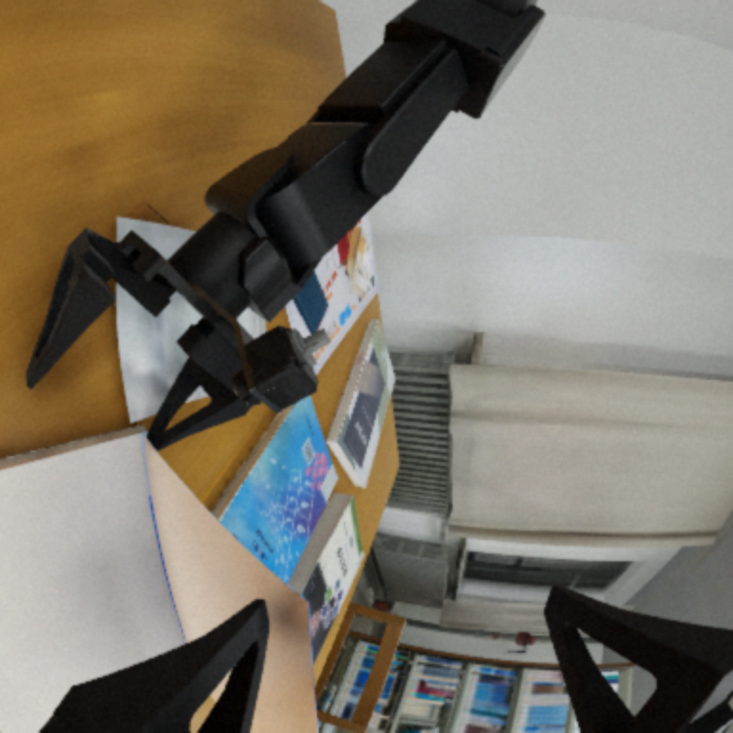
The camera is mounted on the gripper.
Q: Along the gripper's forward direction, how far do the fingertips have left to the spot at (151,287)? Roughly is fine. Say it as you would aloud.
A: ten centimetres
Q: the move, not forward, that aims the claw at the spot at (262,703)? Roughly is fine. Say it as you would aloud.
A: left by seven centimetres, then down by ten centimetres
Q: Ignoring left-right and up-down, how far ahead of the fingers along the tool axis is the spot at (130,117)? Roughly is fine. Say it as you would aloud.
A: twelve centimetres
Q: Would the gripper have to move left or right to meet the spot at (151,287)?
A: left
Q: The gripper should point straight at the spot at (130,117). How far must it move in each in-plane direction? Roughly is fine. Say it as you would aloud.
A: left by nineteen centimetres, then up by twenty-five centimetres
Q: Determine the vertical component, in the gripper camera image, of the spot at (151,287)'s offset from the gripper's pointing line. Roughly is fine. Say it as you would aloud.
A: up by twelve centimetres
